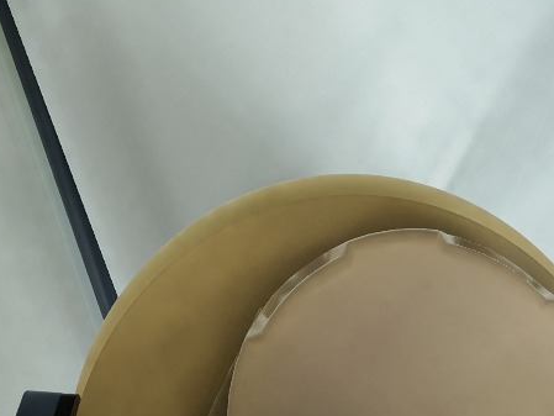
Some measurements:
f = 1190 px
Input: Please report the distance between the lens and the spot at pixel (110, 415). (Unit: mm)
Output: 143 millimetres
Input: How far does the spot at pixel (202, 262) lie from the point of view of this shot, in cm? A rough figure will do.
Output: 14 centimetres
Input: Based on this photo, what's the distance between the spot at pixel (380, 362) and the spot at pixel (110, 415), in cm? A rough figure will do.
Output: 4 centimetres
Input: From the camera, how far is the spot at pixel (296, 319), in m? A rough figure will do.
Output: 0.12 metres
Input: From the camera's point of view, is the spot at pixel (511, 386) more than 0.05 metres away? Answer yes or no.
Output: yes
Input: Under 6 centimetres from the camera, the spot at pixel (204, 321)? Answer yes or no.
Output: no
